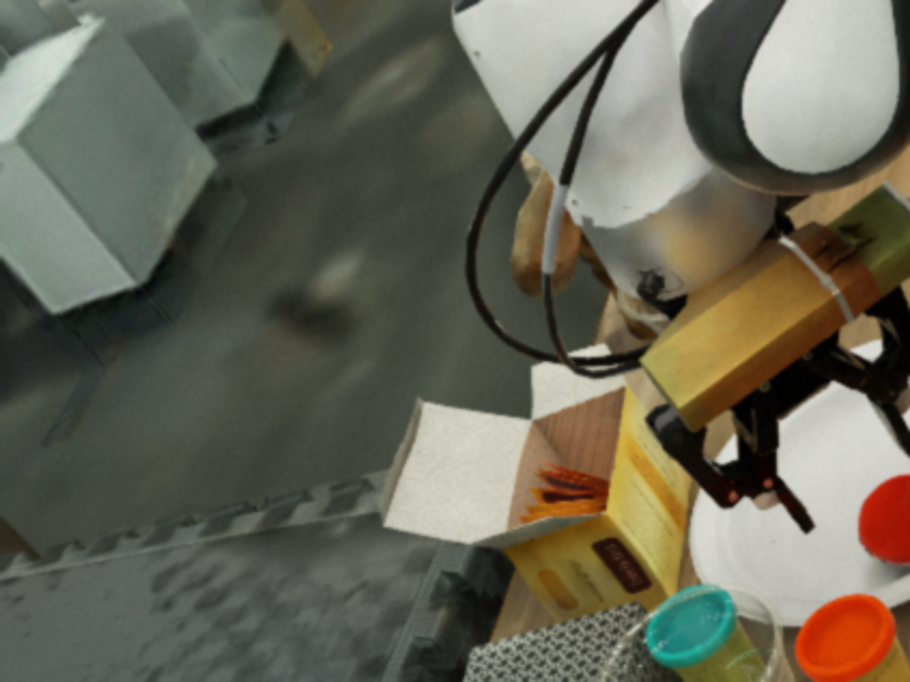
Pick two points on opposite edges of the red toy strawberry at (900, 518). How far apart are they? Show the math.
Actual size ≈ 4.6 cm
Endpoints: (900, 475), (900, 565)
Apparent size = 565 − 475 = 90 px
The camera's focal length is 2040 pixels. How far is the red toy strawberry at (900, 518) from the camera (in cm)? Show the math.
Depth = focal length × actual size ÷ apparent size = 2040 × 4.6 ÷ 90 = 104.3 cm
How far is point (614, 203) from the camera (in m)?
0.894
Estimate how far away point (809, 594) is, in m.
1.097
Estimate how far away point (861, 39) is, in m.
0.767
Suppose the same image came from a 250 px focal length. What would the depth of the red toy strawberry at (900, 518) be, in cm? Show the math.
Depth = focal length × actual size ÷ apparent size = 250 × 4.6 ÷ 90 = 12.8 cm
